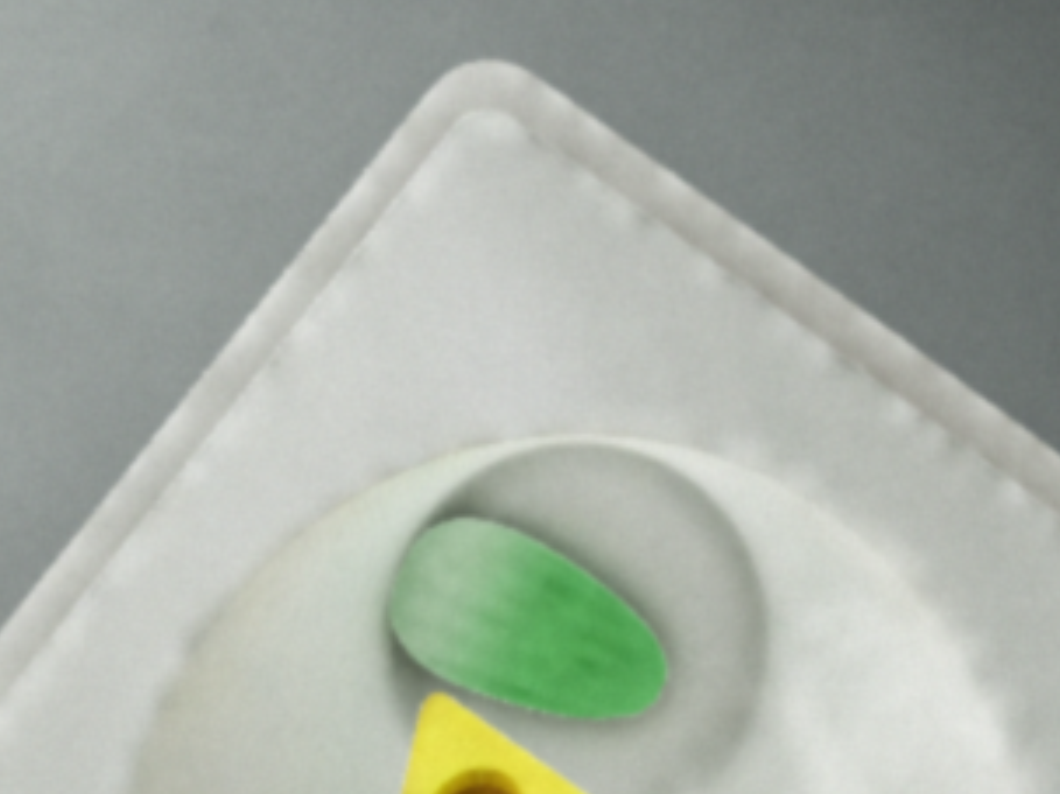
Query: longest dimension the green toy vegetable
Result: 71 mm
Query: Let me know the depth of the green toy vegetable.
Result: 164 mm
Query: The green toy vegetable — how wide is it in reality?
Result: 37 mm
